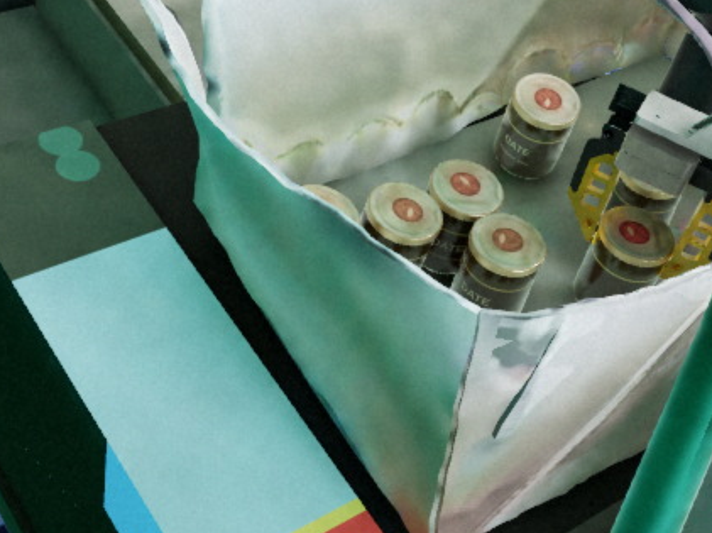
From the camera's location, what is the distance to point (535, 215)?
0.86m

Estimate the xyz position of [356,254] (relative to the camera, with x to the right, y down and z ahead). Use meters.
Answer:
(0.000, -0.005, 0.556)

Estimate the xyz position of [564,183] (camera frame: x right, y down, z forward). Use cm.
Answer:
(15.2, -6.0, 88.5)

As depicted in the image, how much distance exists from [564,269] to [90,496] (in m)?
0.34

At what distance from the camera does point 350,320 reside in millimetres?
604

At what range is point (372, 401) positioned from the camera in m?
0.64

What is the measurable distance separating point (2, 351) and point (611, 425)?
0.41m

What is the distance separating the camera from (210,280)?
2.569 feet

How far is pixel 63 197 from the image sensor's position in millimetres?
798

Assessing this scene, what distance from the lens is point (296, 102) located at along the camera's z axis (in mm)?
789

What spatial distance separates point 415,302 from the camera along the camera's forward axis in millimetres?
545

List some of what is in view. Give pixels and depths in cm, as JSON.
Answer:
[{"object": "jar", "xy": [531, 124], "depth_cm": 82.9}]

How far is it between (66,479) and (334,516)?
0.691ft

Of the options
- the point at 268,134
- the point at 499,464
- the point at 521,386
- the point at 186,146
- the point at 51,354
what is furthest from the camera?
the point at 186,146

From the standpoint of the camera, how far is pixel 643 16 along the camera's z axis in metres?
0.93

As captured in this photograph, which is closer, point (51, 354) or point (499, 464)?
point (499, 464)

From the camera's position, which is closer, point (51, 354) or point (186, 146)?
point (51, 354)

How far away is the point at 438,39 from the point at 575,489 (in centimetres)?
31.9
